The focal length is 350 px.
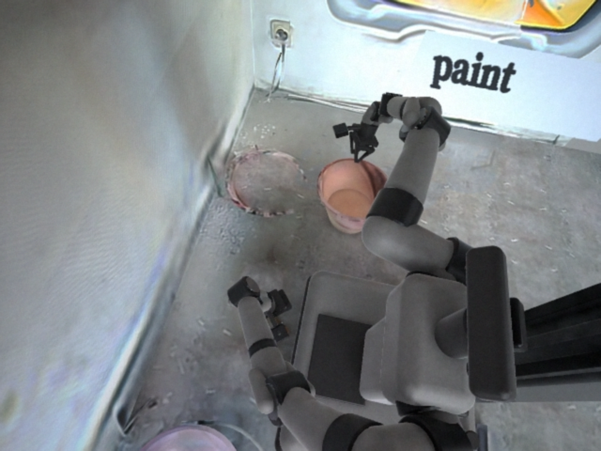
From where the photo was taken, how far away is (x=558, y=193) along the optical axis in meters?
1.461

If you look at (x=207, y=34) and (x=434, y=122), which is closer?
(x=434, y=122)

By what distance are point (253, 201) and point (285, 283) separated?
1.118ft

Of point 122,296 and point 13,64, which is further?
point 122,296

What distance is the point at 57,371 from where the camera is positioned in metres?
0.623

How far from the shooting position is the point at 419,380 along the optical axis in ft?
1.622

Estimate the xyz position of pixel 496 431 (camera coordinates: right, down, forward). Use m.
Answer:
(0.578, 0.609, 1.044)

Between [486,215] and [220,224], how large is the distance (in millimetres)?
1026

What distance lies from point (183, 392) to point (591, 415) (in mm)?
1236

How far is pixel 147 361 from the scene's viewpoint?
103.3 cm

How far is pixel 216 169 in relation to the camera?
129.6 centimetres

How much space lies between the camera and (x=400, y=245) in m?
0.597

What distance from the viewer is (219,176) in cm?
135.0

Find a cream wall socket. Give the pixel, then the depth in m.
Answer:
(271, 22), 1.300 m

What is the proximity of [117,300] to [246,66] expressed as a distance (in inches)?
40.28

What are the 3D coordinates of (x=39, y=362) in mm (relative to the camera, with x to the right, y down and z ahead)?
(-421, 221, 571)

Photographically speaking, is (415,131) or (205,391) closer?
(415,131)

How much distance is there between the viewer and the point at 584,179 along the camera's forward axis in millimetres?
1504
